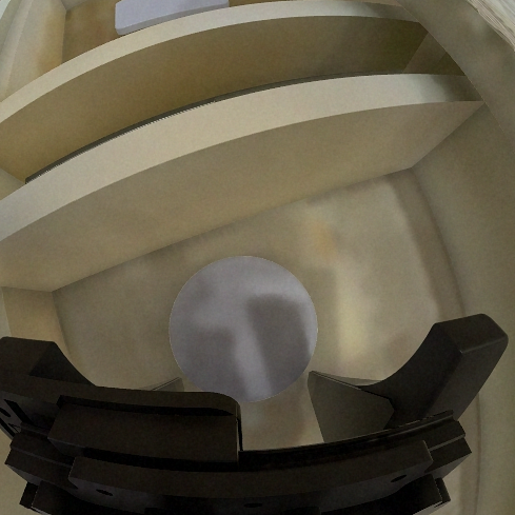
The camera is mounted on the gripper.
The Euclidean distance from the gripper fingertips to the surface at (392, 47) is 23 cm.
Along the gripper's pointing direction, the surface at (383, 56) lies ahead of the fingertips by 7 cm.
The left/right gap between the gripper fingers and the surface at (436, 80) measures 9 cm to the right.
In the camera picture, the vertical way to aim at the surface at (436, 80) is up.
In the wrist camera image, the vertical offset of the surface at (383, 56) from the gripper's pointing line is 19 cm up.
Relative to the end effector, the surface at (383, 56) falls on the right.
